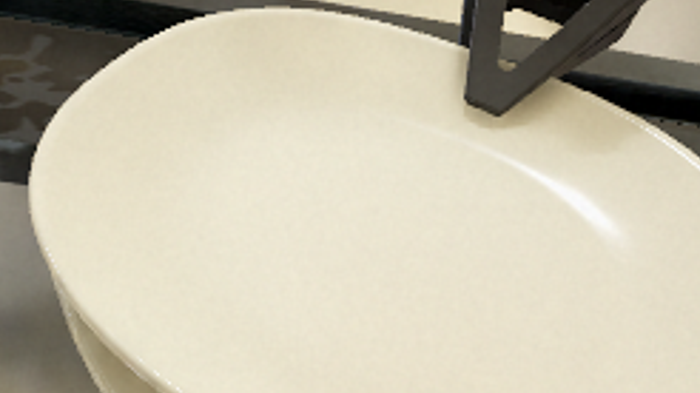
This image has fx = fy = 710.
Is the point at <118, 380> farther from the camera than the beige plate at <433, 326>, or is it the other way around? the beige plate at <433, 326>
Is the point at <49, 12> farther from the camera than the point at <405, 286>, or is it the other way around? the point at <49, 12>
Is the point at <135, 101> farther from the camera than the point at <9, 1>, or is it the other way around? the point at <9, 1>
